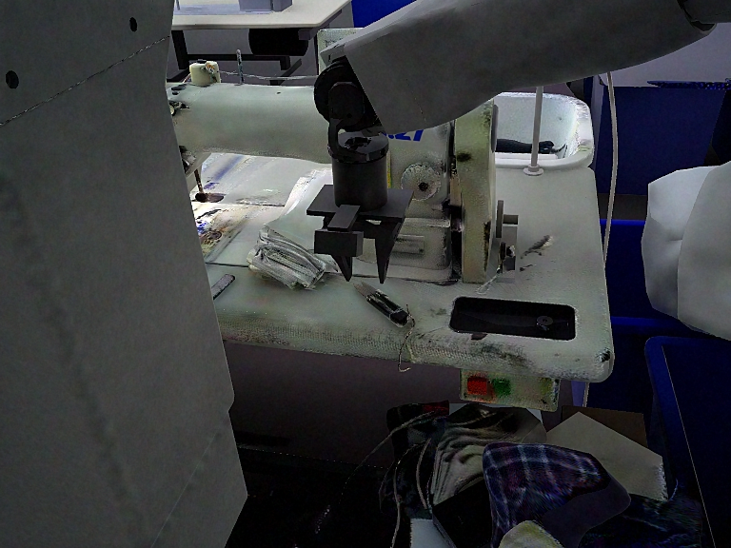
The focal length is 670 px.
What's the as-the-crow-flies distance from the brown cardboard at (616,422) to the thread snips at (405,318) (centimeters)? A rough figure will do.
From the brown cardboard at (616,422) to the thread snips at (405,318) it is 42 cm.
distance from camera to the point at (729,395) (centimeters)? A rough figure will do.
The distance from the camera to the point at (729,395) is 116 cm.
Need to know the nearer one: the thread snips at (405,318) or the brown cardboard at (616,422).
Of the thread snips at (405,318) and the brown cardboard at (616,422), the one in front from the camera's view is the thread snips.
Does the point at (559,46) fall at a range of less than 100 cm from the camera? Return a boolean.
true
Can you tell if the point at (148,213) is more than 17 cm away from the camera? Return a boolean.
true
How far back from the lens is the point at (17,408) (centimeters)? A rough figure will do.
Relative to the camera, the point at (17,408) sits at a depth of 38 cm.
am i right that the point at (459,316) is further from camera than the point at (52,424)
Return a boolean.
true
